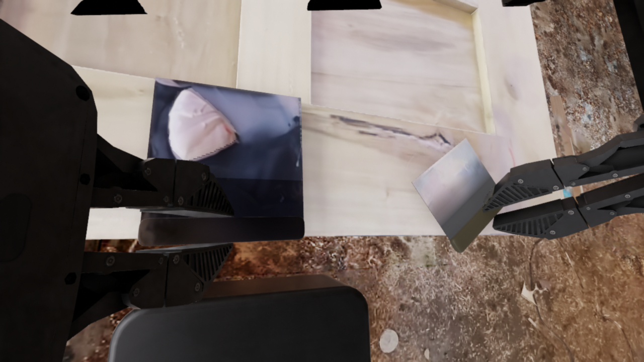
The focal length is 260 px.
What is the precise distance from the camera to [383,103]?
0.33 m

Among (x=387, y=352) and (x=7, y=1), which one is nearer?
(x=7, y=1)

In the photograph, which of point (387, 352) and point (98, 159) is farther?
point (387, 352)

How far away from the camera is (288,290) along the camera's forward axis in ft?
2.11

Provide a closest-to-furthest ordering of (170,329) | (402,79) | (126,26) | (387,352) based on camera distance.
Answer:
(126,26), (402,79), (170,329), (387,352)

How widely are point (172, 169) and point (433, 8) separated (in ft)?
1.45

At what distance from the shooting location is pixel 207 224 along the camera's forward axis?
0.20m

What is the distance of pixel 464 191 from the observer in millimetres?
308

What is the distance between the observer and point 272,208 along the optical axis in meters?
0.22

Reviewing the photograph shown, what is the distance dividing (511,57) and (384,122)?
0.927 feet

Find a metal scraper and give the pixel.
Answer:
(444, 193)

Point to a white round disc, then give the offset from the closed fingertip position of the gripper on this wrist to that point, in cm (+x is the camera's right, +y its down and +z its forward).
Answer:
[391,336], offset (35.5, 57.6, 82.4)

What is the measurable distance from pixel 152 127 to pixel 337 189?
171 mm

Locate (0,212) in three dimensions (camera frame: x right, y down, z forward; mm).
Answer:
(-61, 6, 50)

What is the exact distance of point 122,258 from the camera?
0.309 ft

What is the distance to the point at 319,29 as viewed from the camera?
317 millimetres

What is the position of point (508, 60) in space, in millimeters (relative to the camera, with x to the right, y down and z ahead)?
(296, -191, 409)

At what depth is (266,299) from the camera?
61.0cm

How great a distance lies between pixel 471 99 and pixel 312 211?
0.30m
